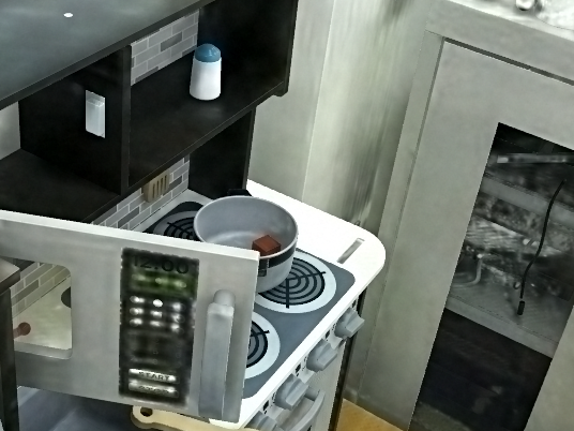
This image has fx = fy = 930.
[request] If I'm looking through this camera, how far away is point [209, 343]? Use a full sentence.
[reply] The camera's distance to point [209, 343] comes out to 58 cm.
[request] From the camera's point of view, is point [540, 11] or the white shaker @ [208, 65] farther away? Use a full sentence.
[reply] From the camera's viewpoint, the farther of the white shaker @ [208, 65] and point [540, 11] is point [540, 11].
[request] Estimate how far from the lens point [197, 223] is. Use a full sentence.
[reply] The camera sees point [197, 223] at a depth of 111 cm.
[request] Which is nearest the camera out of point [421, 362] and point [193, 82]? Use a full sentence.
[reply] In the comparison between point [421, 362] and point [193, 82], the closer to the camera is point [193, 82].
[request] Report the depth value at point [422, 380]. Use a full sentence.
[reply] In this image, the depth of point [422, 380] is roughly 171 cm.
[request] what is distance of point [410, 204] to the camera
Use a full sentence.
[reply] The picture puts point [410, 204] at a depth of 155 cm.
